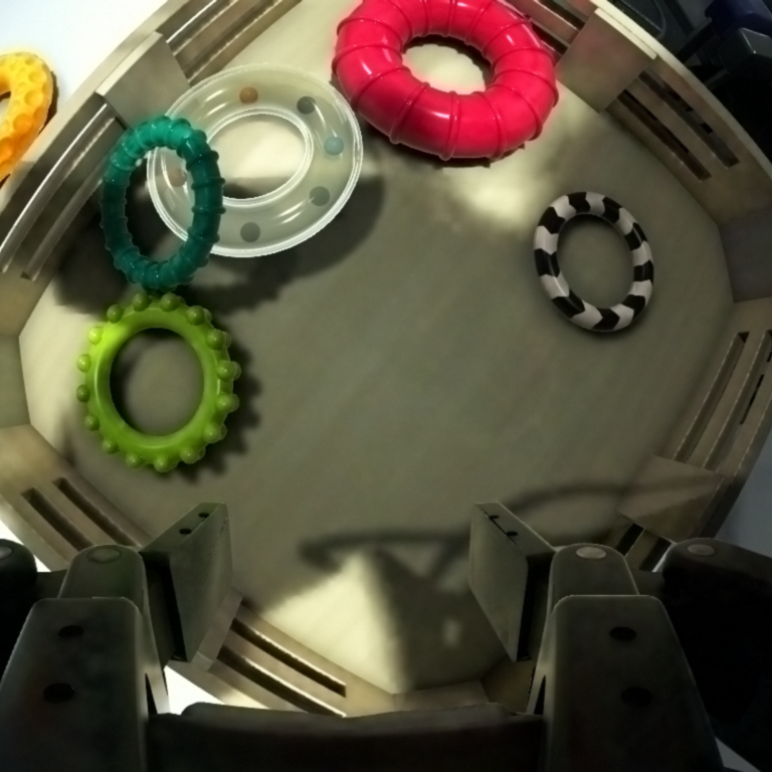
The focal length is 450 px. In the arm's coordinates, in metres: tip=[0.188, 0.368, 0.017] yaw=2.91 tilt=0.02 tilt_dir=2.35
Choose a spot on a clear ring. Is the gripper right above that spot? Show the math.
Clear ring: at (332, 171)
Spot straight below the gripper: (346, 480)
Gap right in the image ~ -0.005 m
Gap up in the image ~ 0.110 m
Image right, in the arm's axes = (cos(yaw), sin(yaw)) = (cos(2.91), sin(2.91)) = (-0.973, 0.230)
Image up, in the arm's axes = (-sin(yaw), cos(yaw)) = (-0.230, -0.973)
Move = gap right * image right + gap up * image up = -0.005 * (-0.973, 0.230) + 0.110 * (-0.230, -0.973) = (-0.020, -0.108) m
New position = tip + move = (0.188, 0.368) + (-0.020, -0.108) = (0.168, 0.260) m
Length of the move = sqrt((-0.020)**2 + (-0.108)**2) = 0.110 m
Lined up (within 0.02 m)? 0.110 >= 0.02, so no
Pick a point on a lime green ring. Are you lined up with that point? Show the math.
Lime green ring: at (213, 402)
Spot straight below the gripper: (346, 480)
Gap right in the image ~ -0.047 m
Gap up in the image ~ 0.030 m
Image right, in the arm's axes = (cos(yaw), sin(yaw)) = (cos(2.91), sin(2.91)) = (-0.973, 0.230)
Image up, in the arm's axes = (-sin(yaw), cos(yaw)) = (-0.230, -0.973)
Move = gap right * image right + gap up * image up = -0.047 * (-0.973, 0.230) + 0.030 * (-0.230, -0.973) = (0.039, -0.040) m
New position = tip + move = (0.188, 0.368) + (0.039, -0.040) = (0.227, 0.328) m
Length of the move = sqrt(0.039**2 + (-0.040)**2) = 0.056 m
Lined up (within 0.02 m)? 0.056 >= 0.02, so no
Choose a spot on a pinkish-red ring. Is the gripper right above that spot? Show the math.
Pinkish-red ring: at (519, 114)
Spot straight below the gripper: (346, 480)
Gap right in the image ~ 0.064 m
Gap up in the image ~ 0.138 m
Image right, in the arm's axes = (cos(yaw), sin(yaw)) = (cos(2.91), sin(2.91)) = (-0.973, 0.230)
Image up, in the arm's axes = (-sin(yaw), cos(yaw)) = (-0.230, -0.973)
Move = gap right * image right + gap up * image up = 0.064 * (-0.973, 0.230) + 0.138 * (-0.230, -0.973) = (-0.094, -0.120) m
New position = tip + move = (0.188, 0.368) + (-0.094, -0.120) = (0.094, 0.248) m
Length of the move = sqrt((-0.094)**2 + (-0.120)**2) = 0.152 m
Lined up (within 0.02 m)? 0.152 >= 0.02, so no
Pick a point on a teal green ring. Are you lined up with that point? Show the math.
Teal green ring: at (193, 259)
Spot straight below the gripper: (346, 480)
Gap right in the image ~ -0.051 m
Gap up in the image ~ 0.077 m
Image right, in the arm's axes = (cos(yaw), sin(yaw)) = (cos(2.91), sin(2.91)) = (-0.973, 0.230)
Image up, in the arm's axes = (-sin(yaw), cos(yaw)) = (-0.230, -0.973)
Move = gap right * image right + gap up * image up = -0.051 * (-0.973, 0.230) + 0.077 * (-0.230, -0.973) = (0.032, -0.087) m
New position = tip + move = (0.188, 0.368) + (0.032, -0.087) = (0.220, 0.281) m
Length of the move = sqrt(0.032**2 + (-0.087)**2) = 0.093 m
Lined up (within 0.02 m)? 0.093 >= 0.02, so no
